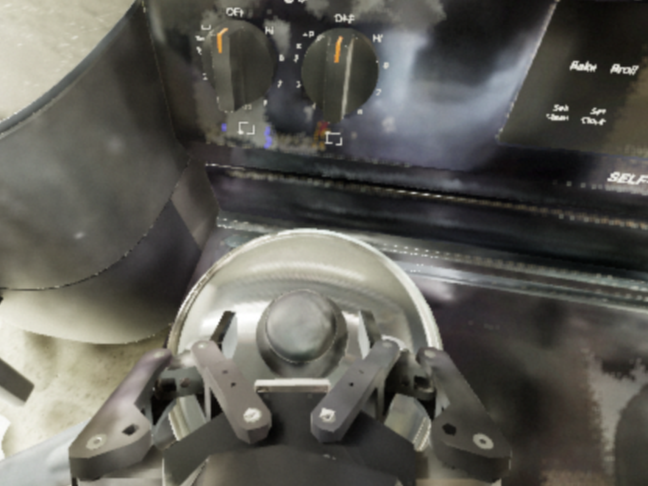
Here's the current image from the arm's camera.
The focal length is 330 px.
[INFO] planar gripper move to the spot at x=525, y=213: right: 8.4 inches, up: 1.9 inches
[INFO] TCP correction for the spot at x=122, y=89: left: 5.1 inches, up: 5.9 inches
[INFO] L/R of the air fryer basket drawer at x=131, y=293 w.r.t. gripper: left
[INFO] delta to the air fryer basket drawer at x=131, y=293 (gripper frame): left: 6.2 inches, down: 1.0 inches, forward: 3.6 inches
